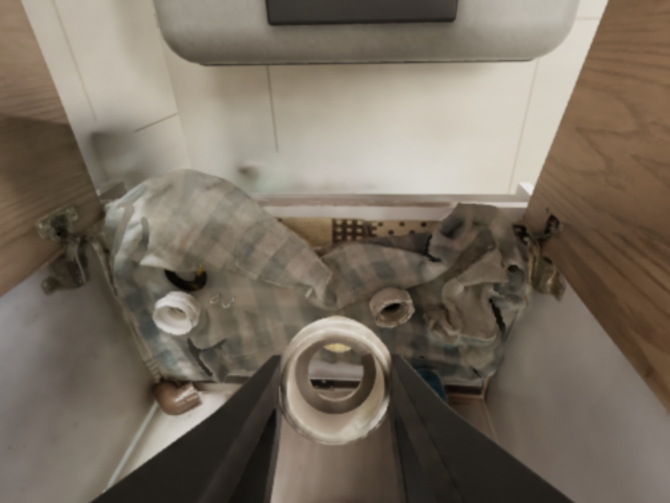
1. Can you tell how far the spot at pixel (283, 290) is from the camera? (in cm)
~44.3 cm
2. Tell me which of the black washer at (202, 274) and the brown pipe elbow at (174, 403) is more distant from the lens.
the brown pipe elbow
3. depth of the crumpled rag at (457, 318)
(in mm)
~434 mm
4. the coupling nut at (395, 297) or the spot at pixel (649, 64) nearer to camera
the spot at pixel (649, 64)
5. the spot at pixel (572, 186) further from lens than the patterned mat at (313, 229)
no
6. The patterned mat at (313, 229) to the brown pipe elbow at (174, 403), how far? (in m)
~0.318 m
